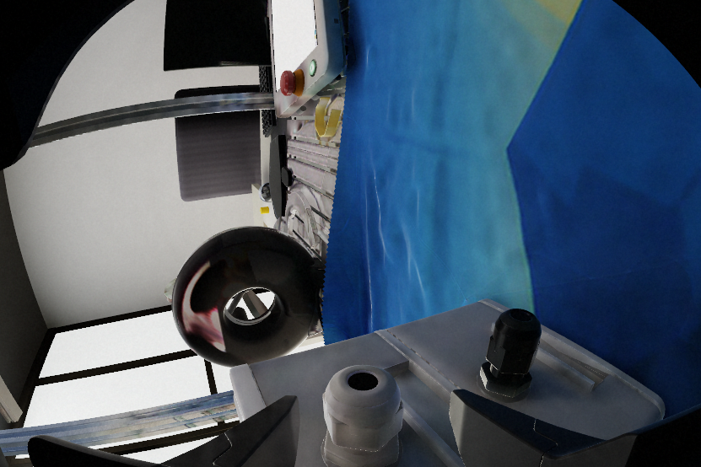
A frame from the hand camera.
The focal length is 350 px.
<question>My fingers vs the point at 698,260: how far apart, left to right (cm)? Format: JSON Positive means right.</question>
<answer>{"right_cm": 16.1}</answer>
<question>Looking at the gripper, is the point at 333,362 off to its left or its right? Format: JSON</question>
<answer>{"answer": "left"}</answer>
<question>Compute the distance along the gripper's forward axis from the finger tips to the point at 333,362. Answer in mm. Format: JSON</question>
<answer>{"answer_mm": 80}</answer>
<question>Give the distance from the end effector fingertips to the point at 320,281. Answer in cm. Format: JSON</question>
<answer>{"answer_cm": 43.4}</answer>
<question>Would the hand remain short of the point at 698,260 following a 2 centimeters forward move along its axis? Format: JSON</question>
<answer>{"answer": false}</answer>
